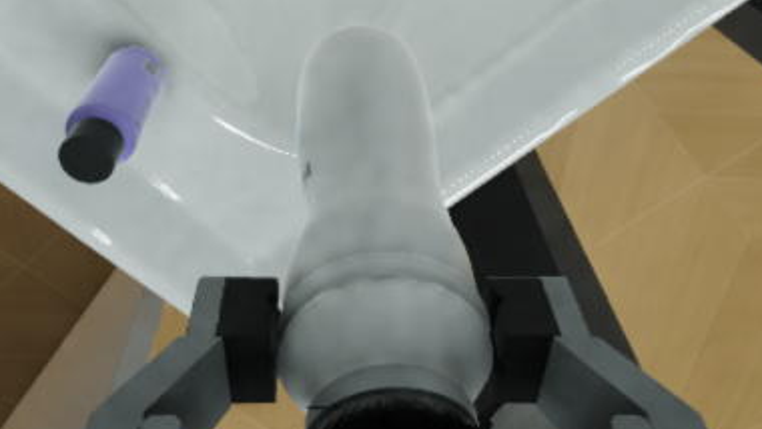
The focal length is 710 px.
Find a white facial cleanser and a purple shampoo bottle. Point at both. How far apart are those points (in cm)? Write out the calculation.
White facial cleanser: at (355, 263), depth ≈ 12.1 cm
Purple shampoo bottle: at (119, 97), depth ≈ 41.1 cm
Gap in the image plane ≈ 14.6 cm
Depth gap = 41.1 - 12.1 = 29.0 cm
Total distance = √(gap in the image plane² + depth gap²) = √(14.6² + 29.0²) = 32.5 cm
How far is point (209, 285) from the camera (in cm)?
13.0
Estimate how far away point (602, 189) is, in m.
1.415
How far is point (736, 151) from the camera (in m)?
1.368
